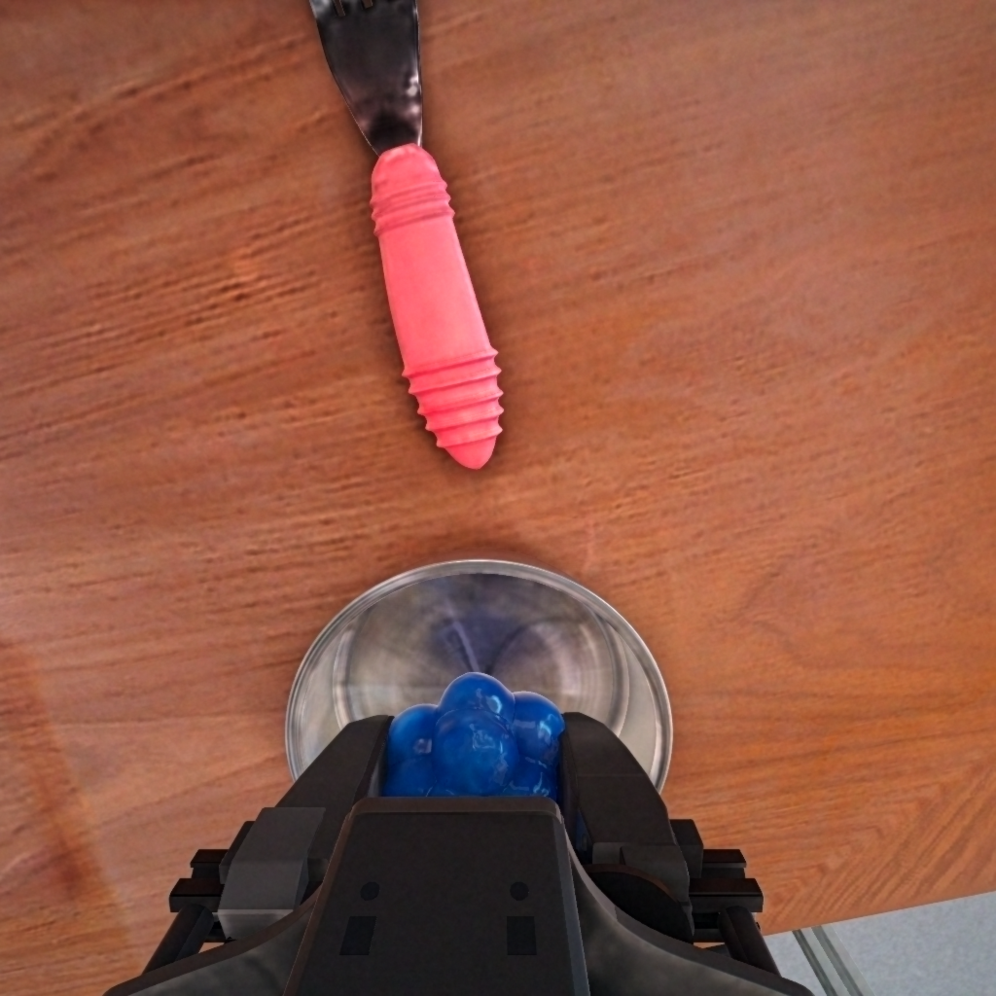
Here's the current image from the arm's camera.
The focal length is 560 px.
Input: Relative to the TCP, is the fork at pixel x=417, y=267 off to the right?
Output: no
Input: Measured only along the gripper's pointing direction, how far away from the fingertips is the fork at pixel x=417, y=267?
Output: 1.4 cm
